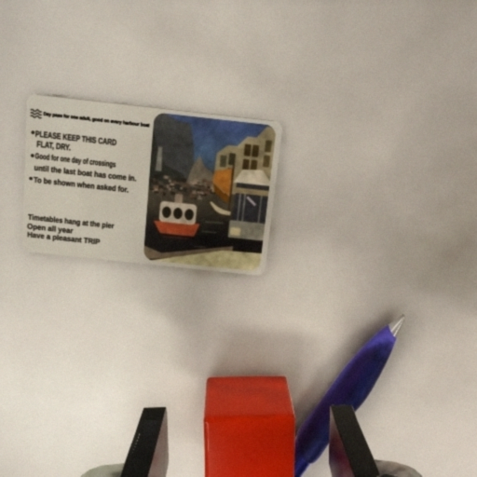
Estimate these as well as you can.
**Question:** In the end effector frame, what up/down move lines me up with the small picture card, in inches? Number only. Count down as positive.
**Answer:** -2.9

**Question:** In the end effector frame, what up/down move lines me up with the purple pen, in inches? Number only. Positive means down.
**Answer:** -0.5

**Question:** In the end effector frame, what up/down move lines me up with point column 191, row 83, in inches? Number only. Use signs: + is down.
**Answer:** -4.3

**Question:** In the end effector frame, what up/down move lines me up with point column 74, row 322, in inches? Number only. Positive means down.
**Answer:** -1.0

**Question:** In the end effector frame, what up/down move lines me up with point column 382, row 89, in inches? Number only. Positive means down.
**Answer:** -4.2

